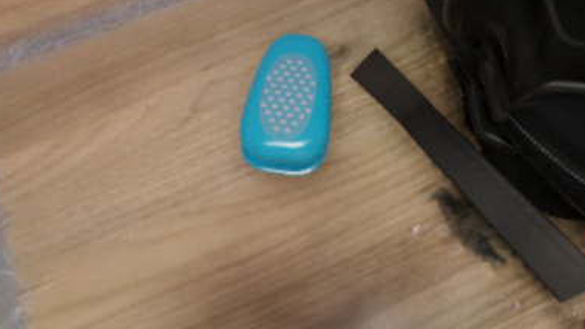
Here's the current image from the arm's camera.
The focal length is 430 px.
Query: Determine whether the surface at [571, 42] or the surface at [229, 138] is closer to the camera.
Result: The surface at [571, 42] is closest.
Query: Are the camera and the surface at [190, 164] separated by more than 0.41 m? Return a boolean.
Result: false
Query: Please report the distance between the lens and the surface at [17, 284].
Result: That's 0.271 m.
